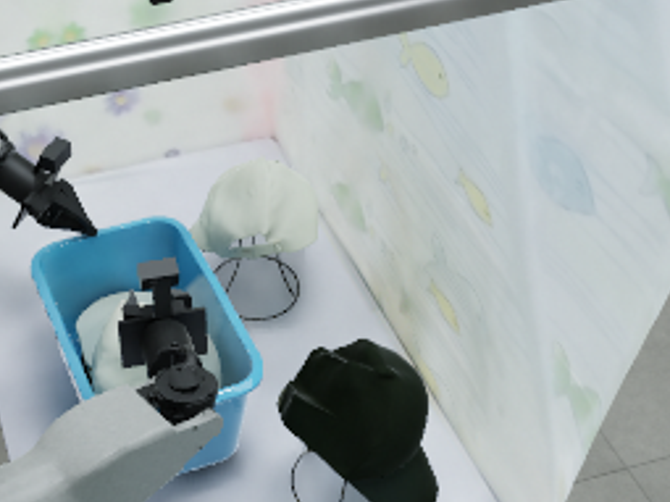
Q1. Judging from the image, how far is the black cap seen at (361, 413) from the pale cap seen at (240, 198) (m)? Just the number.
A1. 0.37

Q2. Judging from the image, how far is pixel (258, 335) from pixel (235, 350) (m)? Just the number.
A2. 0.22

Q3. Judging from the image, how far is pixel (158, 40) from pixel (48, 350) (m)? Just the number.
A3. 1.19

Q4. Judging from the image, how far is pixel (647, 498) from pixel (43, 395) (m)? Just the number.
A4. 1.42

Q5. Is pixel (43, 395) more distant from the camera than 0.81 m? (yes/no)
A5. yes

